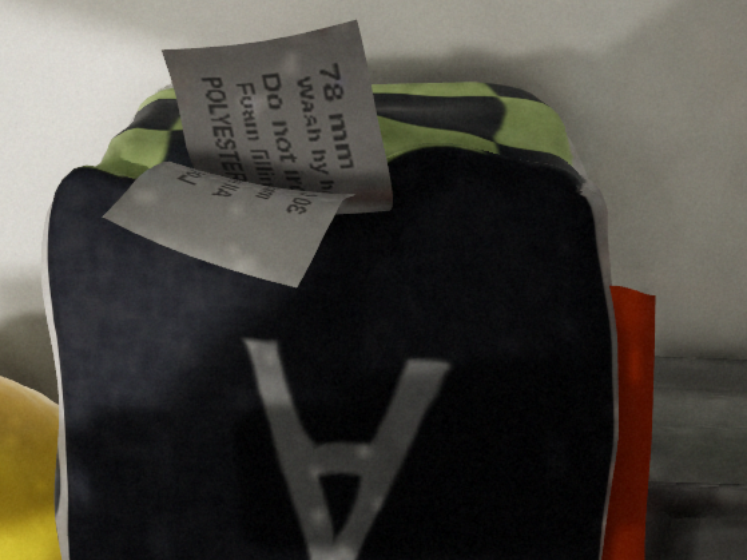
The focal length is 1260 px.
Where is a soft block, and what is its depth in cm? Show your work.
Pixel: (390, 313)
Edge pixels: (56, 375), (654, 342)
Size in pixels = √((654 − 56)² + (375 − 342)²) = 599 px
Physical size ≈ 8.0 cm
Depth = focal length × physical size / size in pixels = 1260 × 8.0 / 599 = 16.8 cm
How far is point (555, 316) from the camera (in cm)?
16.3
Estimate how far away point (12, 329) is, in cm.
24.9
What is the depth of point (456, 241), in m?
0.163
